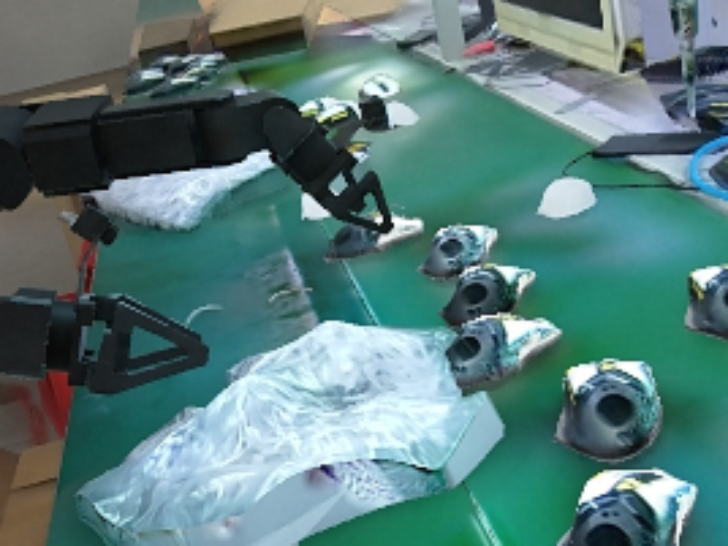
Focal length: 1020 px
Check which of point (256, 107) and point (210, 422) is farther from the camera. -> point (256, 107)
Give the depth of point (370, 370) relative to the camera. -> 86.7 cm
If I'm looking through this camera, how far away is point (408, 408)? -> 79.5 cm
Could you check if point (311, 427) is closer to the camera than 63 cm? Write 1 for yes and 0 for no. -> 0
Which lies at a shorter distance from the camera: point (71, 311) or point (234, 129)? -> point (71, 311)
Not the pixel distance, the real one: how far is point (370, 370) from point (234, 129)? -> 36.8 cm
